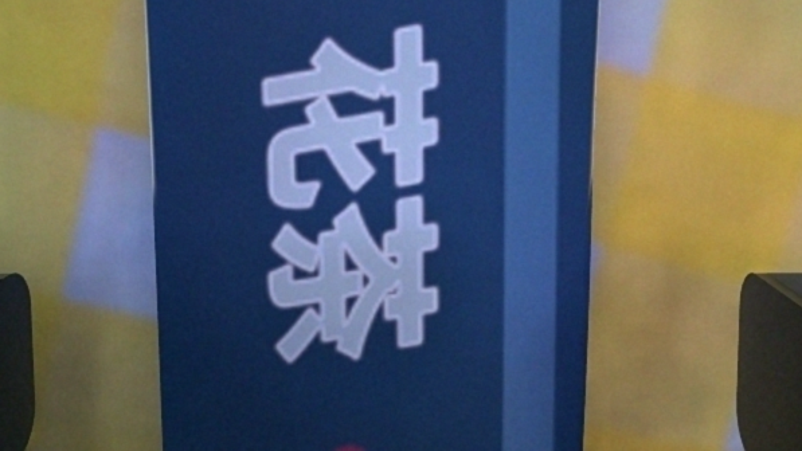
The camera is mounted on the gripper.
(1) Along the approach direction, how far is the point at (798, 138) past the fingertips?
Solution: The point at (798, 138) lies ahead of the gripper tips, along the gripper axis, by 2.8 cm.
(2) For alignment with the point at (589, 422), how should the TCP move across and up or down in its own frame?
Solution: To center the point at (589, 422) on the tool axis, the gripper moves 3.1 cm right and 2.4 cm down.
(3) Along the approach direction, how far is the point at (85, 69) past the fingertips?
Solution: The point at (85, 69) lies ahead of the gripper tips, along the gripper axis, by 2.7 cm.
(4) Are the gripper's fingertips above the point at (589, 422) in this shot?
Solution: Yes.
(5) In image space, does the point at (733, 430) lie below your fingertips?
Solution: Yes.
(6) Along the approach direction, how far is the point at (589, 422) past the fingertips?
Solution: The point at (589, 422) lies ahead of the gripper tips, along the gripper axis, by 2.9 cm.
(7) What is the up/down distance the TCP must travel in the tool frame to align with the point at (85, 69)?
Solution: Measured in the wrist cam image, the point at (85, 69)'s vertical distance from the end effector's aim line is 3.3 cm up.
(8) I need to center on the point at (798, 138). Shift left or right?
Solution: To grasp the point at (798, 138), the jaws have to slide right.
